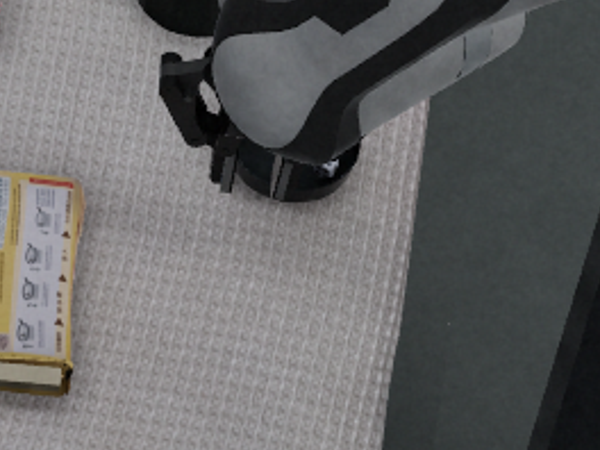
Q1. Distance of the yellow box near x=30, y=303 from the lens? Roughly is fine. Reply in plain English.
A1. The yellow box near x=30, y=303 is at a depth of 308 cm.

Q2. Find the difference in distance from the camera, the surface at x=437, y=242 versus the surface at x=201, y=226. Roughly is fine. Reply in plain English.
A2. Along the viewing axis, the surface at x=437, y=242 lies beyond the surface at x=201, y=226 by 89 cm.

Q3. So how far away from us is the surface at x=3, y=332 in this picture? Roughly is fine. Reply in plain English.
A3. The z-distance from the camera to the surface at x=3, y=332 is 306 cm.

Q4. distance camera the surface at x=223, y=257
Roughly is fine. Reply in plain English.
A4. The surface at x=223, y=257 has a depth from the camera of 315 cm.

